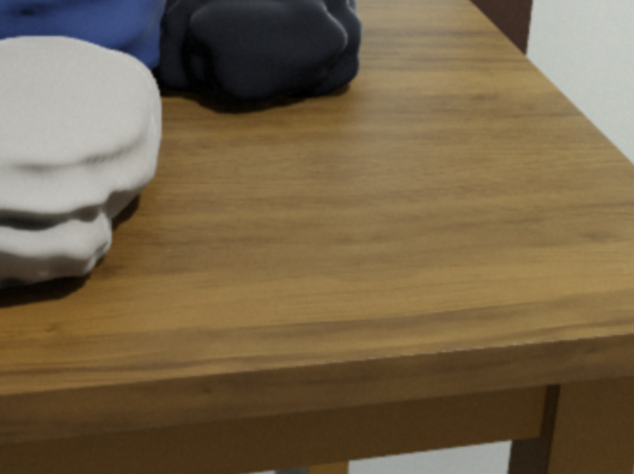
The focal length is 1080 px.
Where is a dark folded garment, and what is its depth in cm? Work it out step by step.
Pixel: (231, 47)
Edges: (163, 13), (360, 20)
Size in the image = √((360 − 163)² + (20 − 13)²) = 197 px
Actual size ≈ 13.5 cm
Distance = focal length × actual size / size in the image = 1080 × 13.5 / 197 = 74.0 cm
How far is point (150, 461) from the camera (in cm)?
52.5
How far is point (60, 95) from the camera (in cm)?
54.0
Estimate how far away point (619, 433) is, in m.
0.585
